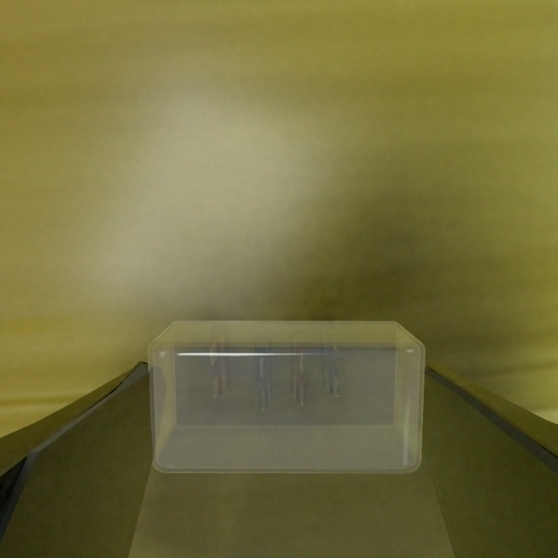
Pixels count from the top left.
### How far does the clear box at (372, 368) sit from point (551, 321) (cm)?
7.6 cm.

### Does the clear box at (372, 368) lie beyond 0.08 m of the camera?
Yes.

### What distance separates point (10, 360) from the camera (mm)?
135 mm.

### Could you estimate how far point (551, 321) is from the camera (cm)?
13.6 cm.

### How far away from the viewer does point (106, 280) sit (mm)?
133 mm.

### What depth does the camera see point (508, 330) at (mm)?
136 mm.

